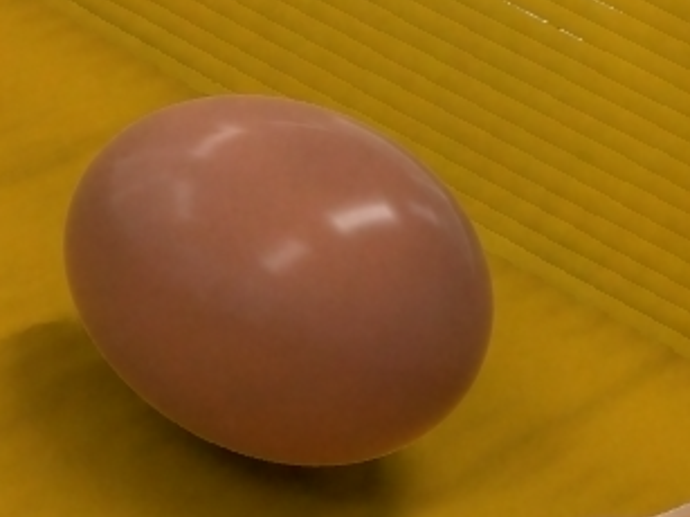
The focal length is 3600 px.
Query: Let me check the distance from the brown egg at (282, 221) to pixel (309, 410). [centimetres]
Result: Around 2.3 cm.
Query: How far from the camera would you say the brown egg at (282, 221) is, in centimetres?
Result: Around 43.0 cm.
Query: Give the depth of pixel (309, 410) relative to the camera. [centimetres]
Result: Around 43.3 cm.
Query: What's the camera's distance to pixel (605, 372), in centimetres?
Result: Around 49.3 cm.
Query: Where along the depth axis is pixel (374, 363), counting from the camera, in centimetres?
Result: Around 43.0 cm.
